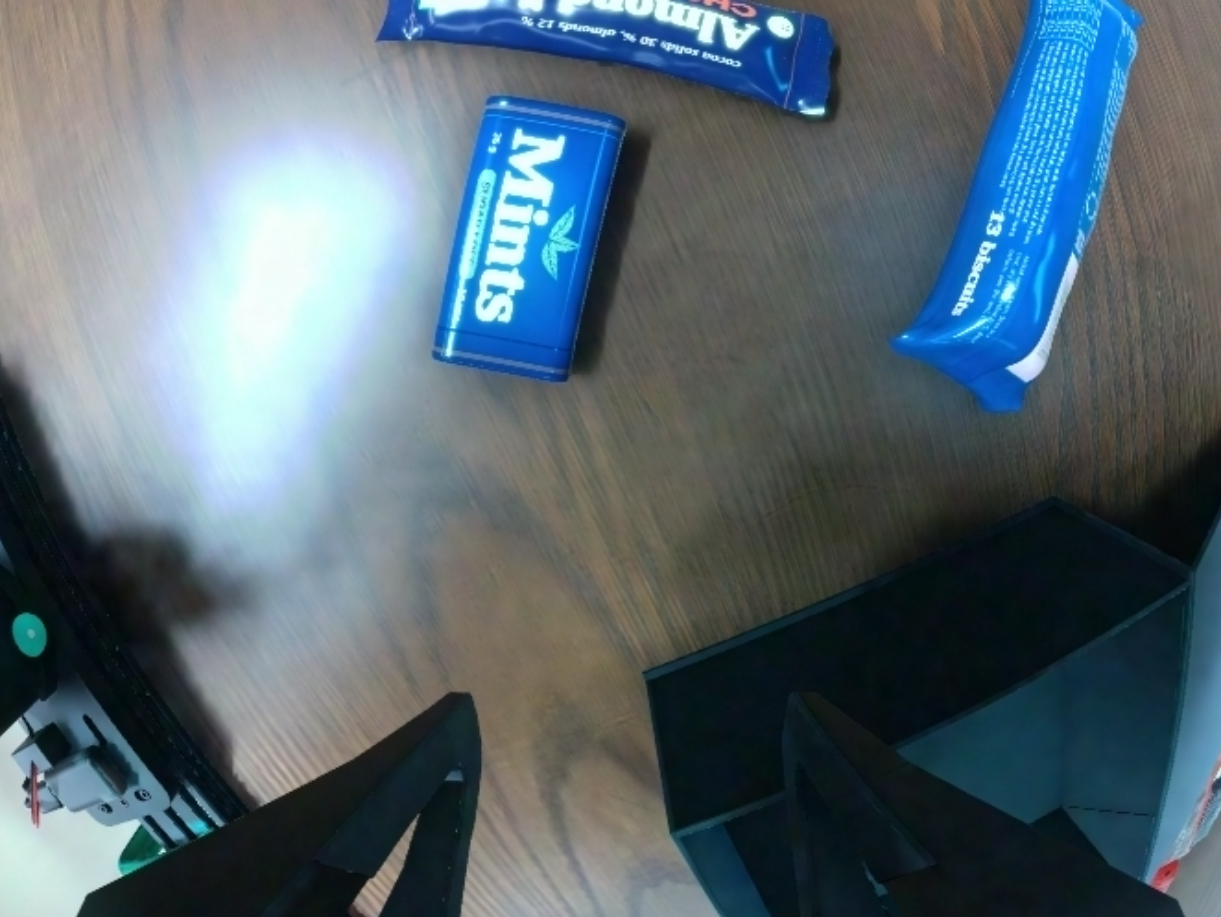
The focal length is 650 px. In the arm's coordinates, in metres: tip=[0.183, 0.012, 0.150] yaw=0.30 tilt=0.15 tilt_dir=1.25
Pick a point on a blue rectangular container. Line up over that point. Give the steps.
Blue rectangular container: at (548, 229)
Where the gripper would land: (612, 518)
Error right in the picture ~ -0.018 m
Error up in the picture ~ 0.092 m
Picture right, in the arm's axes = (cos(yaw), sin(yaw)) = (cos(0.30), sin(0.30)) = (0.955, 0.296)
Picture up, in the arm's axes = (-sin(yaw), cos(yaw)) = (-0.296, 0.955)
Move = error right * picture right + error up * picture up = -0.018 * (0.955, 0.296) + 0.092 * (-0.296, 0.955) = (-0.044, 0.083) m
Goal = tip + move = (0.183, 0.012) + (-0.044, 0.083) = (0.139, 0.095) m
Distance to move = sqrt((-0.044)**2 + 0.083**2) = 0.094 m
Lined up to begin with (within 0.02 m)? 0.094 >= 0.02, so no
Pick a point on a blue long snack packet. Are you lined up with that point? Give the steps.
Blue long snack packet: at (1026, 277)
Where the gripper would land: (612, 518)
Error right in the picture ~ 0.118 m
Error up in the picture ~ 0.086 m
Picture right, in the arm's axes = (cos(yaw), sin(yaw)) = (cos(0.30), sin(0.30)) = (0.955, 0.296)
Picture up, in the arm's axes = (-sin(yaw), cos(yaw)) = (-0.296, 0.955)
Move = error right * picture right + error up * picture up = 0.118 * (0.955, 0.296) + 0.086 * (-0.296, 0.955) = (0.087, 0.117) m
Goal = tip + move = (0.183, 0.012) + (0.087, 0.117) = (0.270, 0.129) m
Distance to move = sqrt(0.087**2 + 0.117**2) = 0.146 m
Lined up (within 0.02 m)? 0.146 >= 0.02, so no
